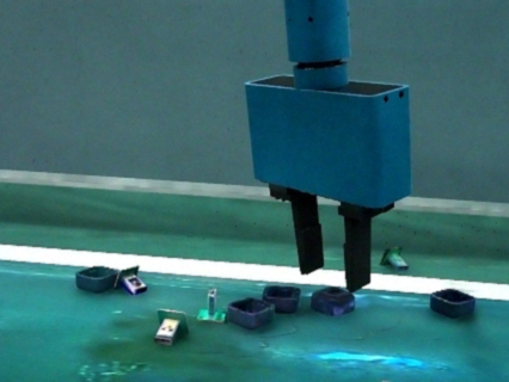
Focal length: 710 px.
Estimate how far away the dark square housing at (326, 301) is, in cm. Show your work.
Real size ≈ 3.7 cm
Edges: (310, 301), (354, 301)
Size in the image = 354 − 310 = 44 px
Distance from the camera = focal length × real size / size in the image = 710 × 3.7 / 44 = 59.7 cm
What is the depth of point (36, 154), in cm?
111.7
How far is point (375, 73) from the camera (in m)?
1.02
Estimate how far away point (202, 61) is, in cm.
105.4
